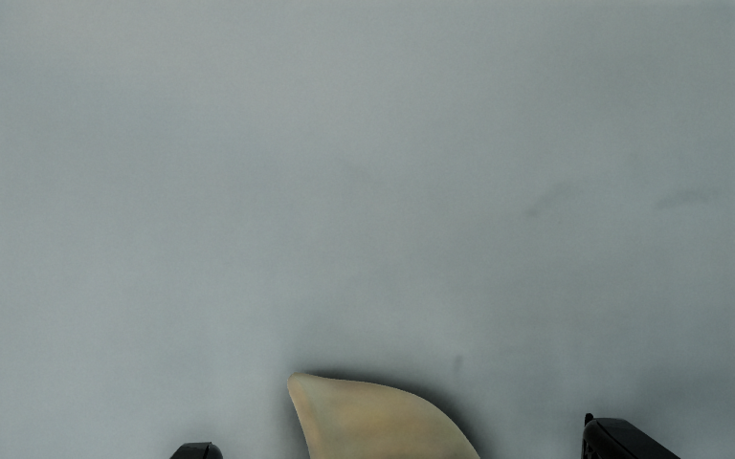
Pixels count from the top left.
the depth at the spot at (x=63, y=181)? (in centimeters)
Approximately 13.6 cm
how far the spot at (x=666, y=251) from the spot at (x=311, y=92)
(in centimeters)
Approximately 6.5 cm
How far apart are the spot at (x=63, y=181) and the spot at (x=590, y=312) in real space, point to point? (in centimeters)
Approximately 9.1 cm
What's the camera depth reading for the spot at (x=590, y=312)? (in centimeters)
Approximately 13.7 cm
